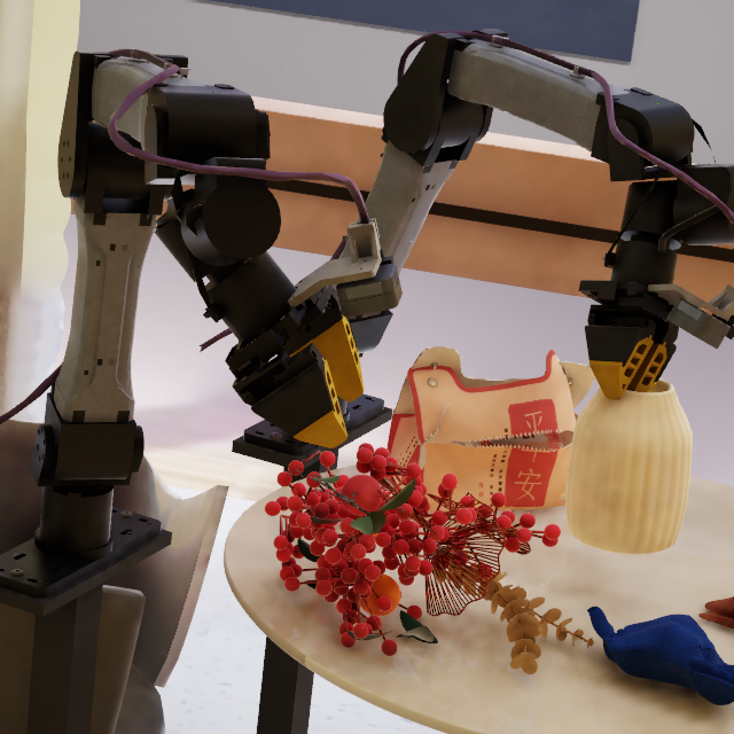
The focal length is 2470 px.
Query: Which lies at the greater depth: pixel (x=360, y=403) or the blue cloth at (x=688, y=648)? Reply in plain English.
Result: It's pixel (x=360, y=403).
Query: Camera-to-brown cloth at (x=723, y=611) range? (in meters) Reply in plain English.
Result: Around 2.25 m.
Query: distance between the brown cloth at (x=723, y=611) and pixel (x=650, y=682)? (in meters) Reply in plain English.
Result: Best guess: 0.17 m.
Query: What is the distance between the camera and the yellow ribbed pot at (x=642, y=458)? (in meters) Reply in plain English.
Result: That's 2.21 m.
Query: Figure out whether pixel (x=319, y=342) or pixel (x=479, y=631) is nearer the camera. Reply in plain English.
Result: Closer: pixel (x=319, y=342)
